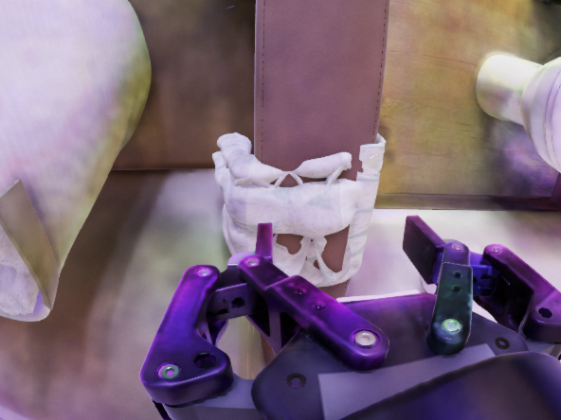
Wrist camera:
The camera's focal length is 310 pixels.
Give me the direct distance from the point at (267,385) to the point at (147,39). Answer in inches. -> They're about 19 in apart.
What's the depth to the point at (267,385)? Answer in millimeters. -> Roughly 66 mm from the viewpoint.
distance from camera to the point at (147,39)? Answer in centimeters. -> Roughly 38 cm from the viewpoint.
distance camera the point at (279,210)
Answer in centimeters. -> About 25 cm from the camera.
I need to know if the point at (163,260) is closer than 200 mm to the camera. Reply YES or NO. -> NO
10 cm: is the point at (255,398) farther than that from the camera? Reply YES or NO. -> NO
